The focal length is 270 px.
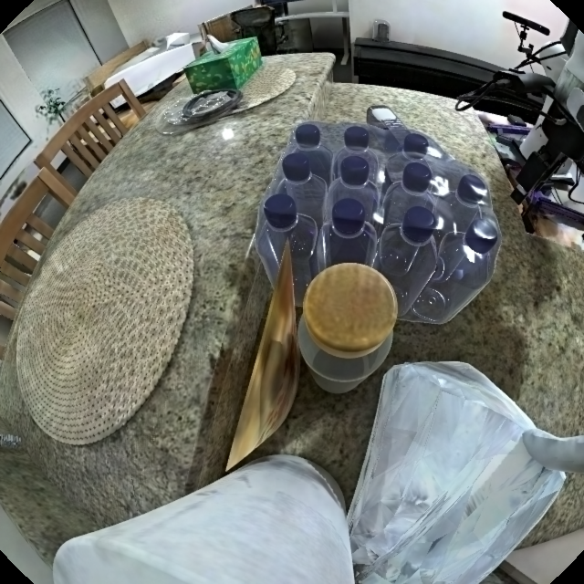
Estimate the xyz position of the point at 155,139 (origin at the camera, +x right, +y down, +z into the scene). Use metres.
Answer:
(-0.300, -0.336, 0.472)

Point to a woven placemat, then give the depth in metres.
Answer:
(133, 317), 0.281 metres

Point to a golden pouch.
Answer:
[280,388]

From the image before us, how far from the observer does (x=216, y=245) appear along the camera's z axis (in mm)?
310

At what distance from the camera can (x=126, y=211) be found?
0.37 m

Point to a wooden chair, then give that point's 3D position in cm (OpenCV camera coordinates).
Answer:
(78, 119), at (-72.4, -58.4, 57.2)

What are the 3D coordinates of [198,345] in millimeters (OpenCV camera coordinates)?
(-96, 55, 260)

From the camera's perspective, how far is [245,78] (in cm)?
52.5

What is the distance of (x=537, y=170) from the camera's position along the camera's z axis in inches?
8.22

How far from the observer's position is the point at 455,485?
0.13m

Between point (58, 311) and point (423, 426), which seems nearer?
point (423, 426)

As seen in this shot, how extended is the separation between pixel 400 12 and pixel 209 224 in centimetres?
194.9

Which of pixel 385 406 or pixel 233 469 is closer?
pixel 385 406

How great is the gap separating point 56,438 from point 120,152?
593 millimetres

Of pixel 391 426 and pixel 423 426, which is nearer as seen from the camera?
pixel 423 426

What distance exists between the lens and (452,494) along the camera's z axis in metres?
0.13

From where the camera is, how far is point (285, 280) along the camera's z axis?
0.645ft

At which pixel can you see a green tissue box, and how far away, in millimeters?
[224,58], 425 millimeters

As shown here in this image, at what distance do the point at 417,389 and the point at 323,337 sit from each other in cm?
11.3

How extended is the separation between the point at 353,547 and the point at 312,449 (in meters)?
0.14

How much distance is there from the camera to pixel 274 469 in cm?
22.0
